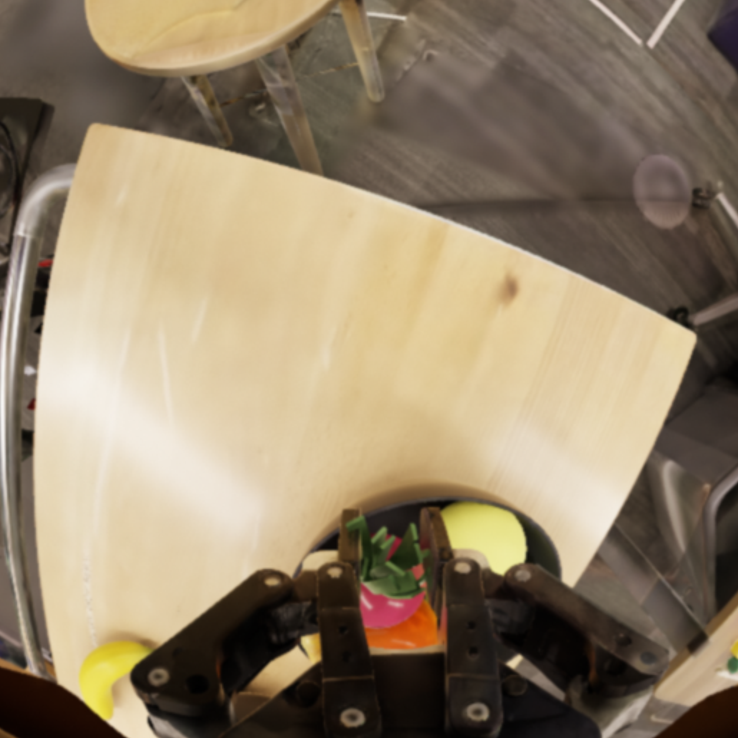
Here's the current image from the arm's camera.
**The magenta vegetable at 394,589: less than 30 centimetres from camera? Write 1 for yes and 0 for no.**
1

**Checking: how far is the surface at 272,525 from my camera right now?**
Close to 30 centimetres.

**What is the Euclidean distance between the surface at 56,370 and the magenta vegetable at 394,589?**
roughly 27 centimetres

